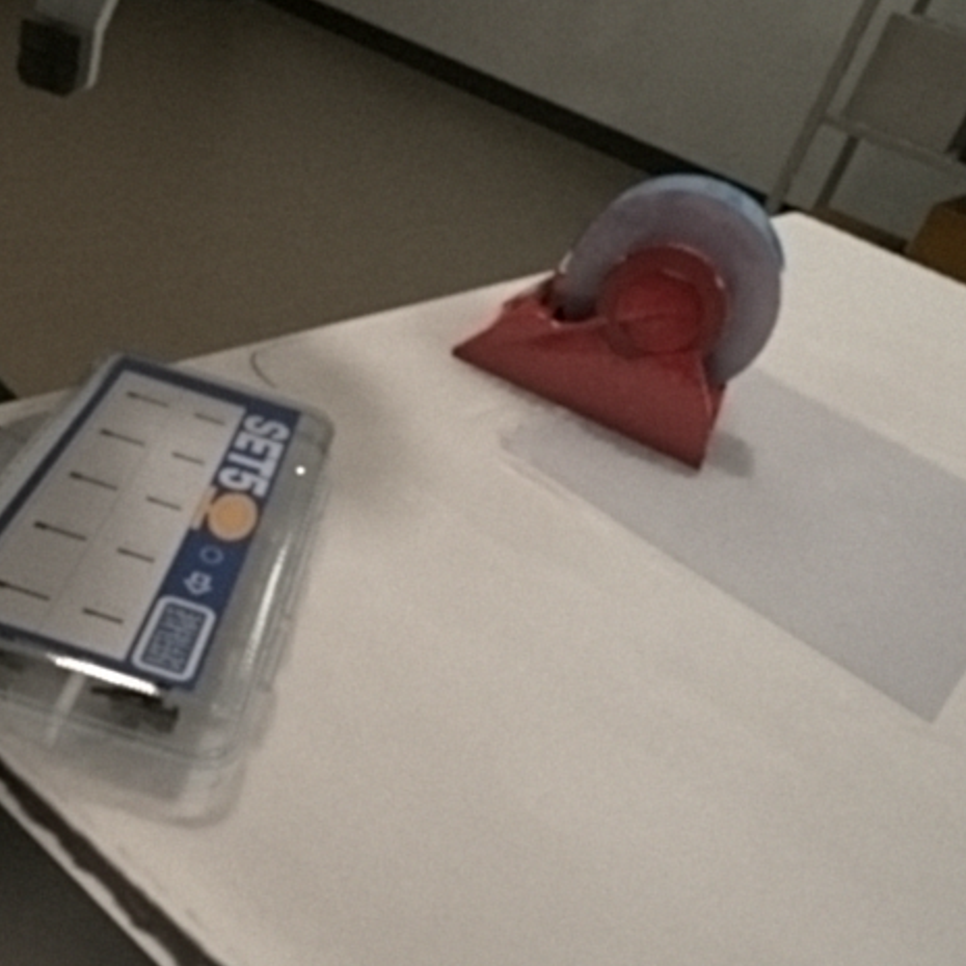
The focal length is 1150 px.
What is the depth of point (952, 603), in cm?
36.0
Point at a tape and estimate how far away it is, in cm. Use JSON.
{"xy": [634, 314], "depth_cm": 38.6}
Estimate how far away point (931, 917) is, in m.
0.240
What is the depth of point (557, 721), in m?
0.262
